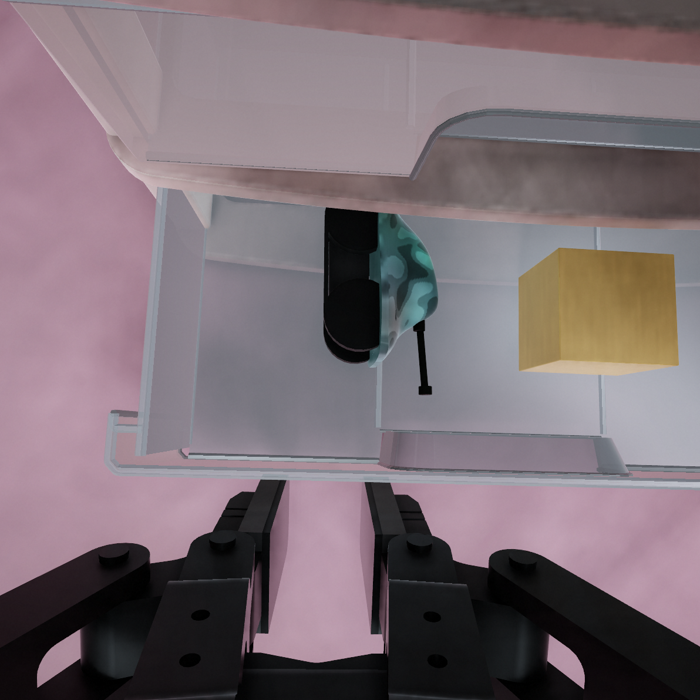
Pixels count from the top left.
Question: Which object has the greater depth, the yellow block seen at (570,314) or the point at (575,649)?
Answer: the yellow block seen at (570,314)

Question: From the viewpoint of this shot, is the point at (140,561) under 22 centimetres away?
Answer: yes

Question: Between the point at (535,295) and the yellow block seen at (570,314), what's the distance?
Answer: roughly 2.0 centimetres

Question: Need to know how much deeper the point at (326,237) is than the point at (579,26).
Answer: roughly 8.7 centimetres

